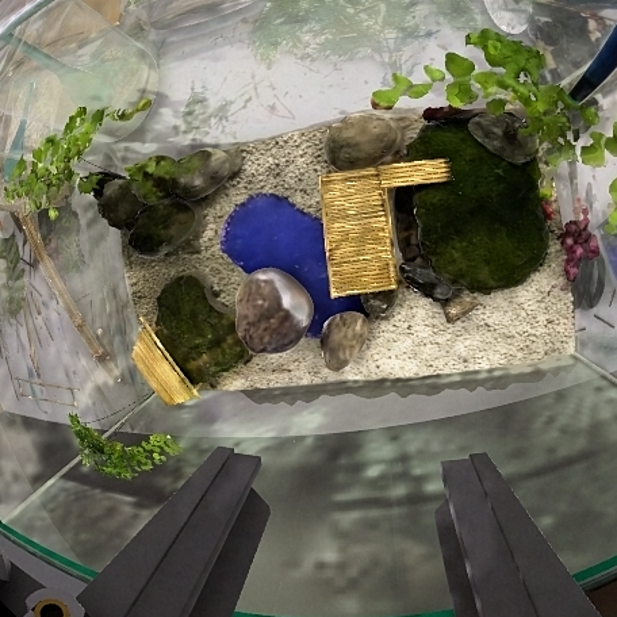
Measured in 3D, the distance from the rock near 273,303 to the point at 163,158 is 163mm.
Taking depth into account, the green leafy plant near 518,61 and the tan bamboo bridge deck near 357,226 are 172mm apart.
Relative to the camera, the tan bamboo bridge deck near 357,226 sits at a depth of 273mm.
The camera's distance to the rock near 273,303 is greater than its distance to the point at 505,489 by 236mm.
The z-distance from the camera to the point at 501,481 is 67mm.
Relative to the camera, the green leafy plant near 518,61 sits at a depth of 124mm.
